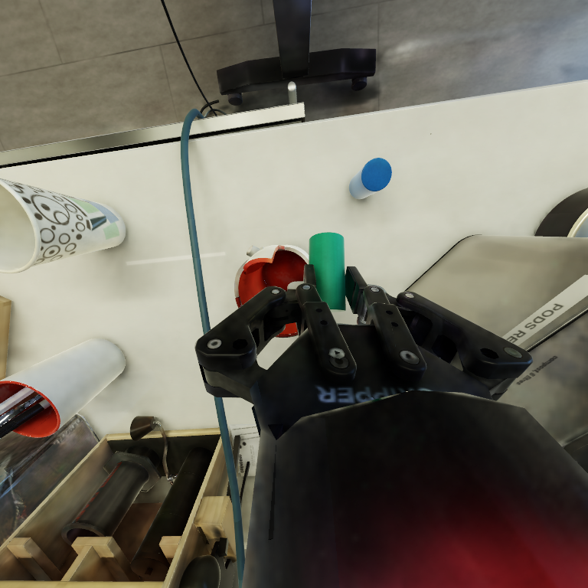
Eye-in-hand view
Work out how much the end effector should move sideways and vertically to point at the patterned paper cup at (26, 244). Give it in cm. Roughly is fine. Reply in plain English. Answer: Translate 33 cm to the left and 0 cm up.
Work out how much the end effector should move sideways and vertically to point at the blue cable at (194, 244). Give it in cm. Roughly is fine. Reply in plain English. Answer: Translate 14 cm to the left and 0 cm up.
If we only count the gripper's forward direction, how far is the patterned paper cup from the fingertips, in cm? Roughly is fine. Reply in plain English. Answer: Around 7 cm to go.
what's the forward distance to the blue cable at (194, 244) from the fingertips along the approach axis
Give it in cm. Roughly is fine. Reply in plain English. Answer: 7 cm ahead.
